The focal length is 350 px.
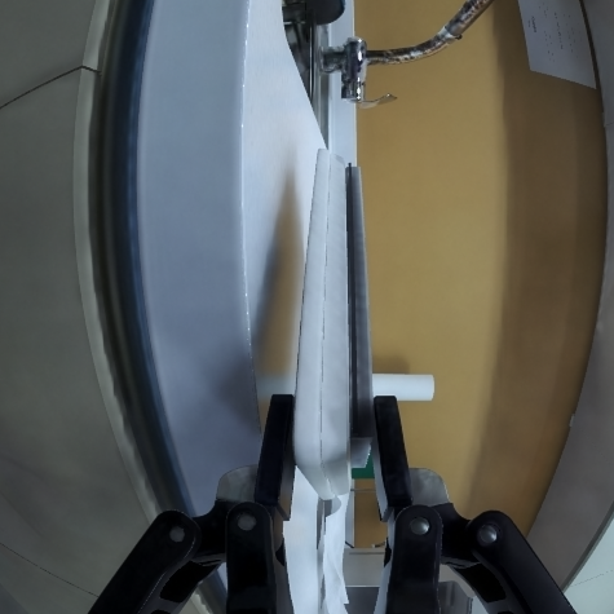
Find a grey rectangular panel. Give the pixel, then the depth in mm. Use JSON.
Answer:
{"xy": [330, 445], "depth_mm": 96}

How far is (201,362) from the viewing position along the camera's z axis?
0.14 m

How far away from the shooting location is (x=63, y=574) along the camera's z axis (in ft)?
0.85

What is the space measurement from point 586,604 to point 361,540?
869mm

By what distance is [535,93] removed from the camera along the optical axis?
22.88 inches

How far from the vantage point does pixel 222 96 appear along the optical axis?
0.11 metres

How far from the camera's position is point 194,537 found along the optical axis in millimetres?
72

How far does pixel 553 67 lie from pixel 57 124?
95.9 centimetres

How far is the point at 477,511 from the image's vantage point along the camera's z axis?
0.87m

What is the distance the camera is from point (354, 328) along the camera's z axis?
0.13 m

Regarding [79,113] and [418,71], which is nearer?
[79,113]

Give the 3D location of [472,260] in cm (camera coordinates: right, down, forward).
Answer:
(36.1, -10.3, 70.3)

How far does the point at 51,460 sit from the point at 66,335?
11.6cm

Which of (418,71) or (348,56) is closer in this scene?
(348,56)

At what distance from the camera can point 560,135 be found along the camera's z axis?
59.6 cm

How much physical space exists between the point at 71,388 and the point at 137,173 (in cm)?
13.1

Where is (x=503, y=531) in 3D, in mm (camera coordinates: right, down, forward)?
(48, 57, 65)
